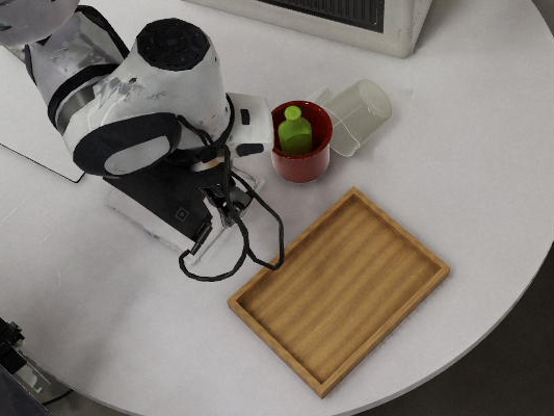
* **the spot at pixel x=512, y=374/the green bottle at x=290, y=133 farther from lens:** The spot at pixel x=512, y=374.
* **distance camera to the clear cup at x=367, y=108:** 1.2 m.
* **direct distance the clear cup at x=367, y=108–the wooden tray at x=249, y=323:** 0.3 m.
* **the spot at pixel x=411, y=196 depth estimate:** 1.2 m.
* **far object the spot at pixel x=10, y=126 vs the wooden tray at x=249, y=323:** The spot at pixel x=10, y=126.
